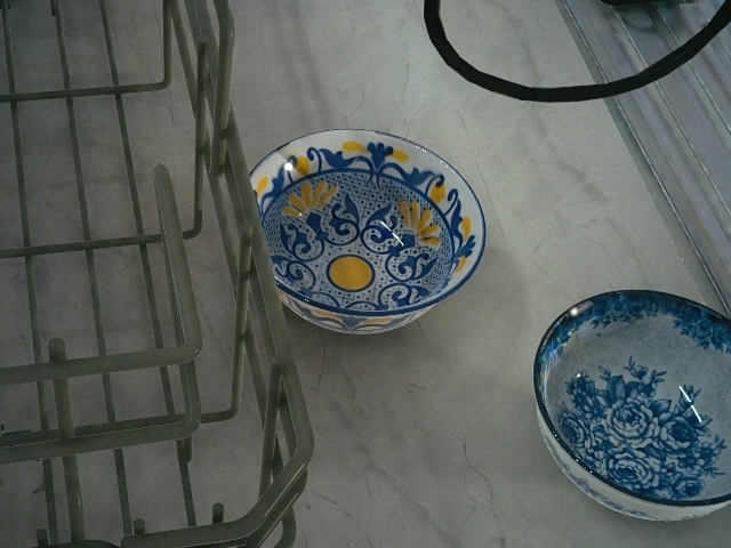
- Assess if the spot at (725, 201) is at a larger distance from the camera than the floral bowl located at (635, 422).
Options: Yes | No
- Yes
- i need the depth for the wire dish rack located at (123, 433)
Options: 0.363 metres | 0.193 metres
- 0.363 metres
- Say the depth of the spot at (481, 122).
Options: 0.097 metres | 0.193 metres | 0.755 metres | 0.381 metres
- 0.755 metres
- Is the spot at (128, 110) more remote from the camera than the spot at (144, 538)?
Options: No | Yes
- Yes
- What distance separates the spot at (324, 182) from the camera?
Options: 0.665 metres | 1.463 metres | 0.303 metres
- 0.665 metres
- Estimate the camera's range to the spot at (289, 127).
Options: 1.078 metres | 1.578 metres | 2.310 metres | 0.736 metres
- 0.736 metres
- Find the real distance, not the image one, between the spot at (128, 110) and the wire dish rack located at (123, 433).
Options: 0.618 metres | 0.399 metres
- 0.399 metres
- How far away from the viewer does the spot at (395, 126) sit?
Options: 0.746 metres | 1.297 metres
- 0.746 metres
